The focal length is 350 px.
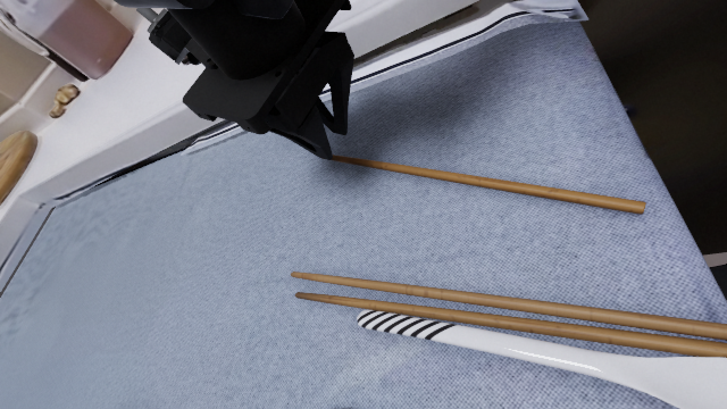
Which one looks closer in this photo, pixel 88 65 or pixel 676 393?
pixel 676 393

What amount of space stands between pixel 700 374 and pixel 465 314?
9.2 cm

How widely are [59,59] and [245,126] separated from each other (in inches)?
34.18

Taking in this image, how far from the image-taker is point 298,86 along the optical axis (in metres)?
0.193

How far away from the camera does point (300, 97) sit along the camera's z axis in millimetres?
196

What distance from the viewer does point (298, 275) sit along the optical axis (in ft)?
0.853

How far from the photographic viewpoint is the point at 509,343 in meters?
0.163

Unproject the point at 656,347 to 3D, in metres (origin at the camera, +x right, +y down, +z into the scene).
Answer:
(0.121, 0.059, 0.143)

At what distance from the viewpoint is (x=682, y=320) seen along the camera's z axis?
14.3cm

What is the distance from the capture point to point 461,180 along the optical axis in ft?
0.754

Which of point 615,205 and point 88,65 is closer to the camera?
point 615,205

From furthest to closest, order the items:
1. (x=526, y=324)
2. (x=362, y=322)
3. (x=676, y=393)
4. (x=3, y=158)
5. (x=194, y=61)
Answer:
(x=3, y=158), (x=194, y=61), (x=362, y=322), (x=526, y=324), (x=676, y=393)

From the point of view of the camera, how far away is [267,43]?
0.578 ft

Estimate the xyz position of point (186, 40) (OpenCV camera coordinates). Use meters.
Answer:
(-0.123, -0.114, 0.240)

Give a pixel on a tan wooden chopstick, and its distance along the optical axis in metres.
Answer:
(653, 319), 0.147 metres

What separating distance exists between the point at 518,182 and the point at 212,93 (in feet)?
0.613

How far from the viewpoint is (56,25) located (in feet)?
2.155

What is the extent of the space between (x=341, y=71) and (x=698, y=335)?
0.711 ft

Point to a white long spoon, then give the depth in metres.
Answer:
[699,393], 0.132 metres
